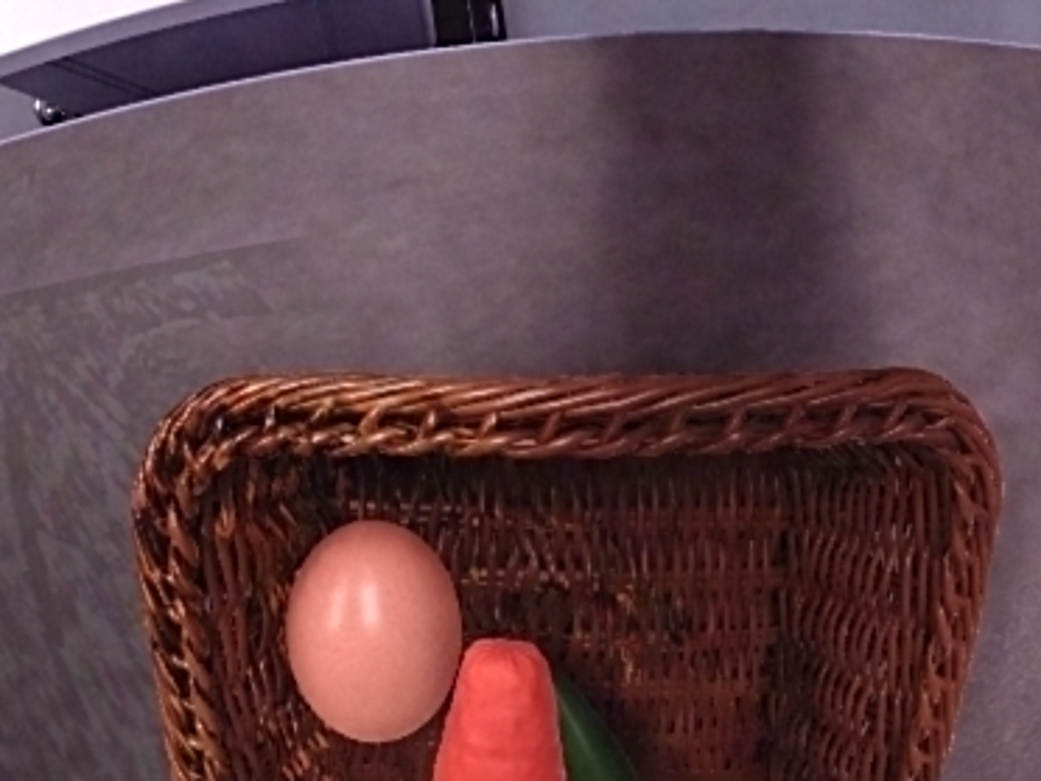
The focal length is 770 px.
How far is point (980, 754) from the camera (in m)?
0.241
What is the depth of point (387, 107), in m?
0.205
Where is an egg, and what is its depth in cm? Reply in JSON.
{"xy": [395, 606], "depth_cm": 16.7}
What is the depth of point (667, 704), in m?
0.218
